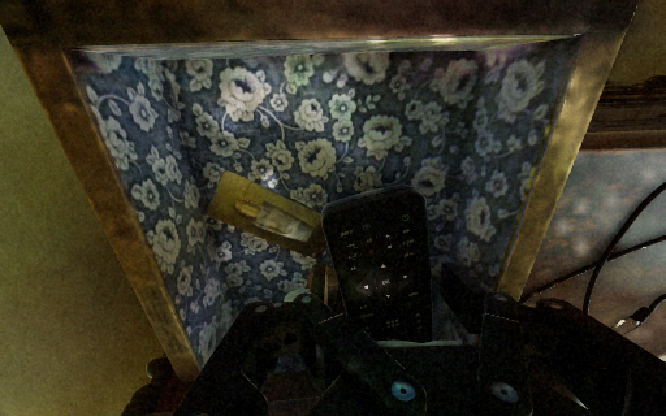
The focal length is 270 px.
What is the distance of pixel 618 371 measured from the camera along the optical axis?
8.3 centimetres

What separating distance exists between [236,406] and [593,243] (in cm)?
30.4

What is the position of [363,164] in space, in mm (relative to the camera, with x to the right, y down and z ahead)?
(17, -24, 151)

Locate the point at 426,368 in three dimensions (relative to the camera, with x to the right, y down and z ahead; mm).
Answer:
(28, 48, 81)

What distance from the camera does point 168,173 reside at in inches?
4.79

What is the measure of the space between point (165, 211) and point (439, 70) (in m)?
0.143

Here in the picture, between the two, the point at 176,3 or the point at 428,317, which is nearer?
the point at 176,3

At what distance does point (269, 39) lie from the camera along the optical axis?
3.02 inches

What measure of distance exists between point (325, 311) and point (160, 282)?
0.069 m

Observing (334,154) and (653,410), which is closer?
(653,410)

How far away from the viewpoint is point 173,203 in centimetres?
12.5

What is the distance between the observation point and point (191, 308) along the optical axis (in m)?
0.136

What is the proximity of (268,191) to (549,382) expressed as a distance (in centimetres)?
17.4

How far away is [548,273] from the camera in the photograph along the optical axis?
25.0 centimetres

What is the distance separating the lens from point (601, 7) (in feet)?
0.256

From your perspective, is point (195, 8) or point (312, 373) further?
point (312, 373)

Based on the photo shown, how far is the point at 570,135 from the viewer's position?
0.314 feet
